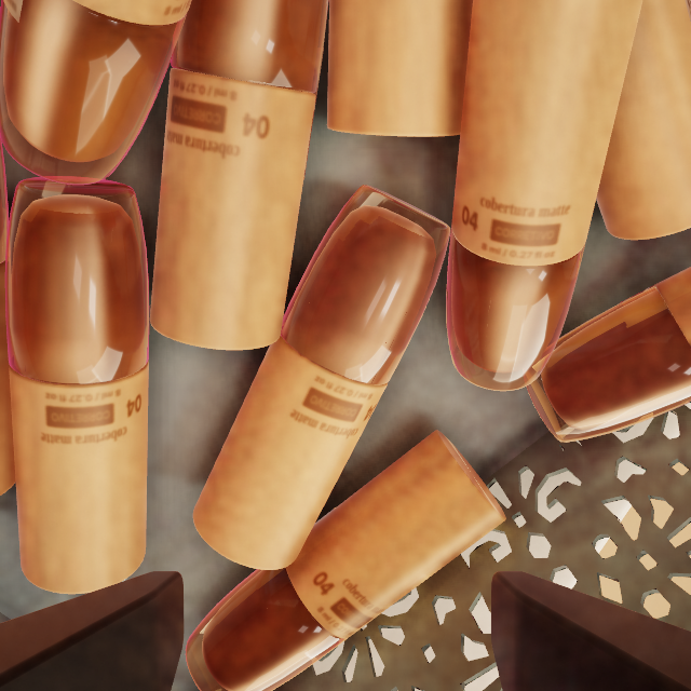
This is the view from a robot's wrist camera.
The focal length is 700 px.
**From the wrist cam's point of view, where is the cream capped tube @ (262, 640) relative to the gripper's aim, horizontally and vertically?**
0.019 m left and 0.038 m down, then it's aligned.

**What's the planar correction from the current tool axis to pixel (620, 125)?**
Move 0.056 m right and 0.078 m up to align with pixel (620, 125).

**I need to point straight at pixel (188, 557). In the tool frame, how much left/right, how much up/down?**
To line the gripper up with pixel (188, 557) in its own frame, it should move 0.041 m left and 0.025 m down.

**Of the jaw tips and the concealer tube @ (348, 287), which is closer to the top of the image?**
The concealer tube @ (348, 287) is nearer the top of the image than the jaw tips.

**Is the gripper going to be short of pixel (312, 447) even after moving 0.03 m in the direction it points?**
yes

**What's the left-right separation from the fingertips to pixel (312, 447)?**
About 0.006 m left.

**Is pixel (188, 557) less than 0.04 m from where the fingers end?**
no

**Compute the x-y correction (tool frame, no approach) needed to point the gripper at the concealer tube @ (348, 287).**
It needs 0.002 m right and 0.046 m up.

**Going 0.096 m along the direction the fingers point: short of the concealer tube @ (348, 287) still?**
no

